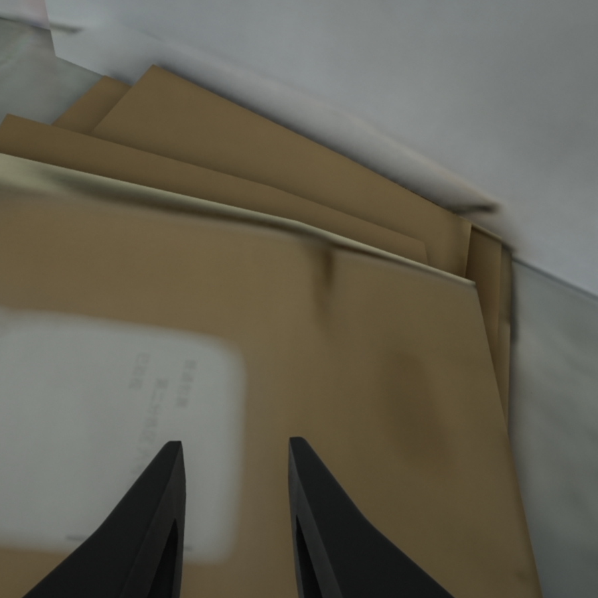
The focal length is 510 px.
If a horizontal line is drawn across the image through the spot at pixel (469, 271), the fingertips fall below it.
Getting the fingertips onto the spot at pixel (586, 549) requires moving 0.148 m to the right, 0.116 m down and 0.061 m forward.
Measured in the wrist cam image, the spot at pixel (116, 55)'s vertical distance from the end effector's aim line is 0.072 m up.
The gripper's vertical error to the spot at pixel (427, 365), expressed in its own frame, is 0.037 m down.
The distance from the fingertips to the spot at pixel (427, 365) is 0.119 m.
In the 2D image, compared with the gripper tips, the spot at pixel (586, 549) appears lower.
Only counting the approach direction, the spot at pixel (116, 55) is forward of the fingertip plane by 0.241 m.
